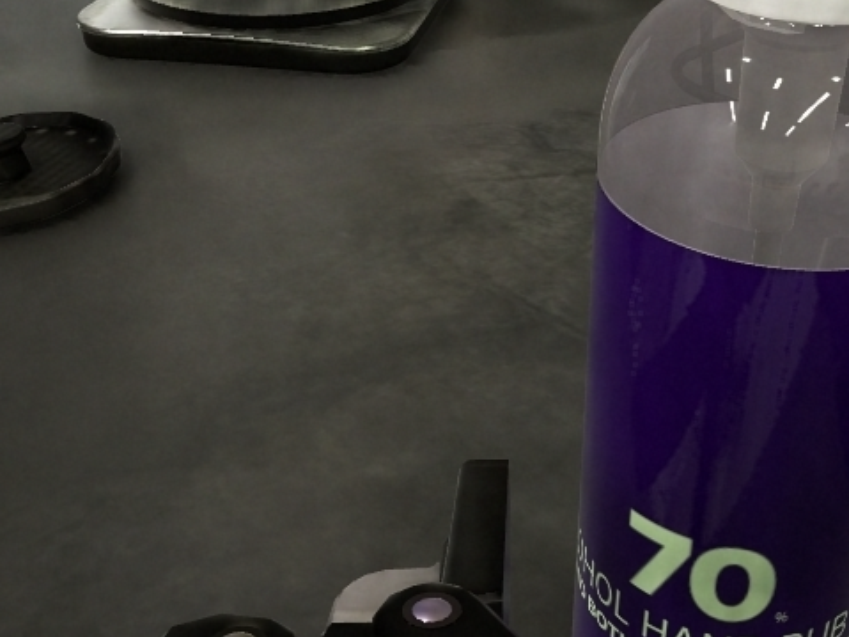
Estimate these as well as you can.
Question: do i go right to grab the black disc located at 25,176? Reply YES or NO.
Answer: NO

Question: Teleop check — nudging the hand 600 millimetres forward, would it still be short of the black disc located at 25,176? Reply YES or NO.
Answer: NO

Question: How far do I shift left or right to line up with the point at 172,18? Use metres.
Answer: 0.197 metres to the left

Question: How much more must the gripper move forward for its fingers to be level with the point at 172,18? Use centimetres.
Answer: 38.4 centimetres

